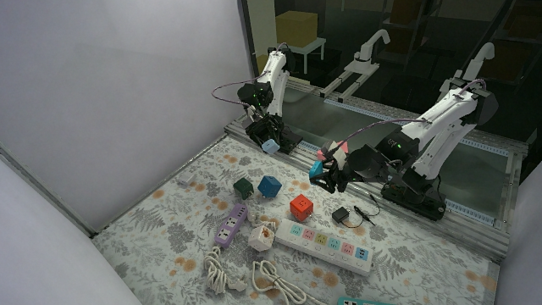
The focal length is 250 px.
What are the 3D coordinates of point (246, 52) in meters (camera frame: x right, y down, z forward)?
(-0.127, -0.511, 1.286)

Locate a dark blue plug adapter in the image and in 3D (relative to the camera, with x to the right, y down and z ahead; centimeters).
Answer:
(271,190), at (0.2, 14.0, 93.7)

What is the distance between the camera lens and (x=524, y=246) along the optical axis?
2.210 ft

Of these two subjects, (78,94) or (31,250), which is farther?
(78,94)

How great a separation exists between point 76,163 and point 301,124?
94.9 cm

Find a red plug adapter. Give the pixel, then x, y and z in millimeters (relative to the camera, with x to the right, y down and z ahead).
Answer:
[299, 206], at (98, 185, 870)

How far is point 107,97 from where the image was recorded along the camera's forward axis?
2.803 ft

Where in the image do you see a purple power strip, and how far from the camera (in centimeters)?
(222, 239), 83.6 centimeters

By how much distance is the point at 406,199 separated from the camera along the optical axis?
2.880 ft

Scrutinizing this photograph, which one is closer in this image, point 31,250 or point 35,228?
point 31,250

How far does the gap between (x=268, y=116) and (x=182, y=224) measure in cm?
50.5

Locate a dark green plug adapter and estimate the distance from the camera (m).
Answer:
(240, 190), 0.949 m

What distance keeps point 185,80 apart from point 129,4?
31.9cm

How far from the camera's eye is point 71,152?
83.0 cm

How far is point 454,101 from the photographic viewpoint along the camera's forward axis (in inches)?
24.00

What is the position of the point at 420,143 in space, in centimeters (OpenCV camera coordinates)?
(35.7, -2.1, 60.3)

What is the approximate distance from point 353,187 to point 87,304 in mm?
861

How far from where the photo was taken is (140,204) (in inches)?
39.94

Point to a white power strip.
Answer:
[356,255]

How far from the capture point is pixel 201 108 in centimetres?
118.3

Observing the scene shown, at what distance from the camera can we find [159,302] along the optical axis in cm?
73.8

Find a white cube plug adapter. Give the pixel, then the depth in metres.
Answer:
(257, 238), 0.779 metres

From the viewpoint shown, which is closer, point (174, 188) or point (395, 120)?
point (395, 120)
